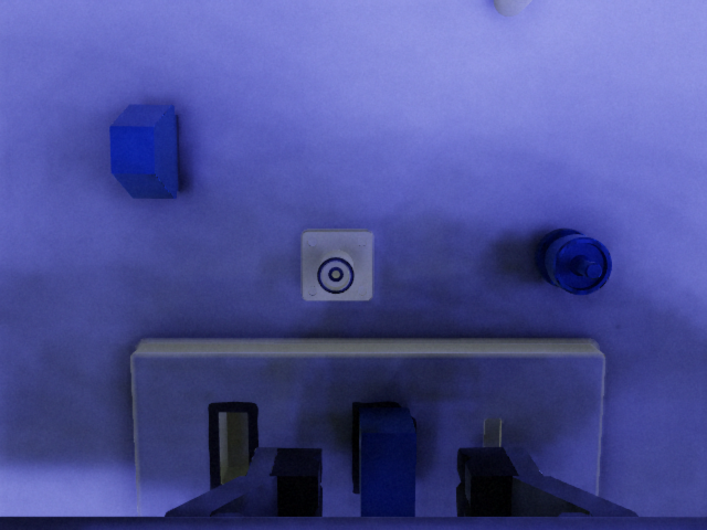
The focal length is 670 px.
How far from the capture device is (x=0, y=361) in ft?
0.567

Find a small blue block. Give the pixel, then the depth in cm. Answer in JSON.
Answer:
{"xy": [156, 169], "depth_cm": 14.1}

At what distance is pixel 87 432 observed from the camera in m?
0.175

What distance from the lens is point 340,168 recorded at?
16.6 centimetres

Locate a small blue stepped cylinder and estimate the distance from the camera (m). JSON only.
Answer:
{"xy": [566, 268], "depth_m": 0.156}

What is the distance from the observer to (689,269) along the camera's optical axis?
17.0 cm

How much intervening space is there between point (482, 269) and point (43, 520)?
0.366 ft

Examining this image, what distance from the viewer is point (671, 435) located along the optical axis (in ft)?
0.576

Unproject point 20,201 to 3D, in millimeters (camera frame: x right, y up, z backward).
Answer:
(-83, 16, -167)

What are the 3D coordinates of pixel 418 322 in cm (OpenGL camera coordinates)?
(1.7, -1.5, -17.1)

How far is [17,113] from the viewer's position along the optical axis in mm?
164

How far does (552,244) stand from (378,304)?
45 millimetres

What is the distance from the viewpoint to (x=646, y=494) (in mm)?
178

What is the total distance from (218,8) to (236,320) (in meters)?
0.077

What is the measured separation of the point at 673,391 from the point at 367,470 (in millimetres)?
84

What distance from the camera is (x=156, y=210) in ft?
0.549
